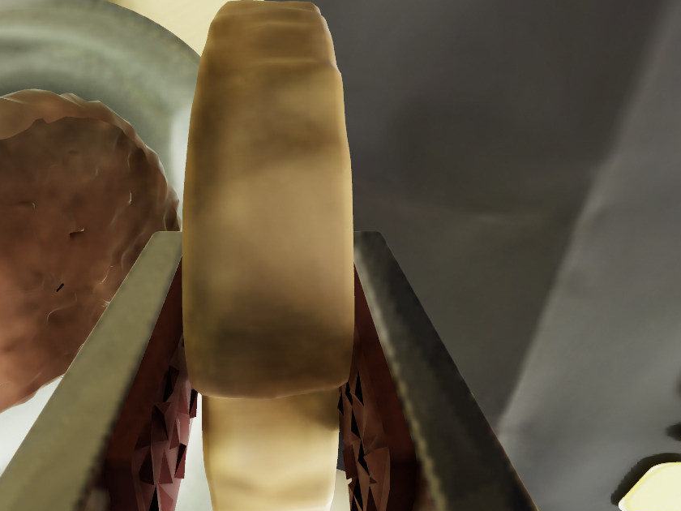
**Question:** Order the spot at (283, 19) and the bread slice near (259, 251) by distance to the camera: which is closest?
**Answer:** the bread slice near (259, 251)

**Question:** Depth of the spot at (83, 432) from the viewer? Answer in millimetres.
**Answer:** 34 mm

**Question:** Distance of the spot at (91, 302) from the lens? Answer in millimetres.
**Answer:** 120 mm

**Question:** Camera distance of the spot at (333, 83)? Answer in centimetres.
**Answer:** 5 cm

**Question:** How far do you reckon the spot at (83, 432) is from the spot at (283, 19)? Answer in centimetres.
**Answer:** 6 cm

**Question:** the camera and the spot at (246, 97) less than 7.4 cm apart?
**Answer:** yes

